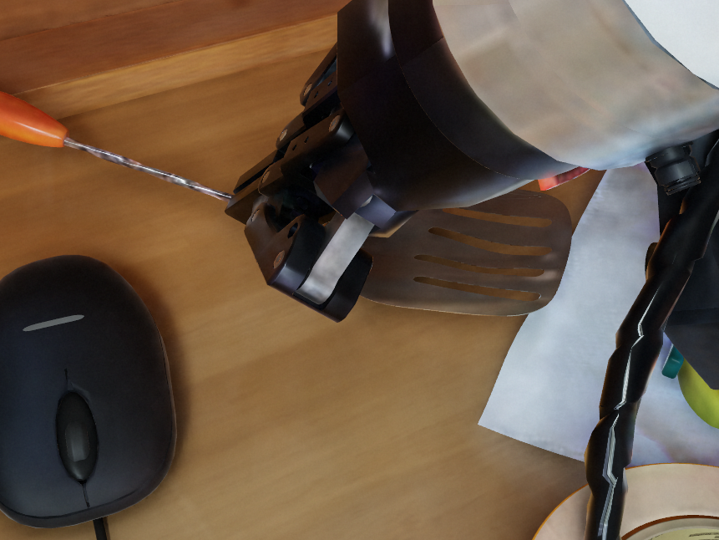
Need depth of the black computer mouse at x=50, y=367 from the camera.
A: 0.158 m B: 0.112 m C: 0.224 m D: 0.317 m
D
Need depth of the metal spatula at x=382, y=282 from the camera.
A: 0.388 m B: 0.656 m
A
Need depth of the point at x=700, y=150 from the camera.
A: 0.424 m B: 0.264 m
B
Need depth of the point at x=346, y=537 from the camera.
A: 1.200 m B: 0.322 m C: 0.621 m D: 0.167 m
B
